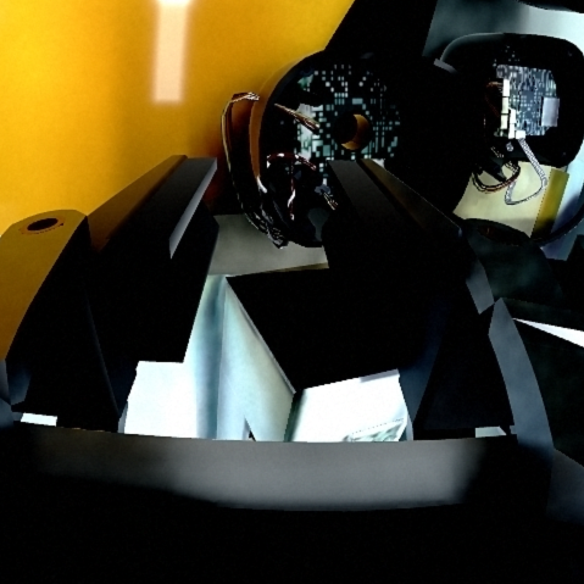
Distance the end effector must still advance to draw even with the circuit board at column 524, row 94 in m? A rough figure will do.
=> 0.09
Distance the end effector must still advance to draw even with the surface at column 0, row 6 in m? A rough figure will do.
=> 0.03
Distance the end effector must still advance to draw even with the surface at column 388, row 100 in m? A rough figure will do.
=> 0.07
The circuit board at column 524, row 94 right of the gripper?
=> Yes
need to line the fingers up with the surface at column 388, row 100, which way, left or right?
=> right
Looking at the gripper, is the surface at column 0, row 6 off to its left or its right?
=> left
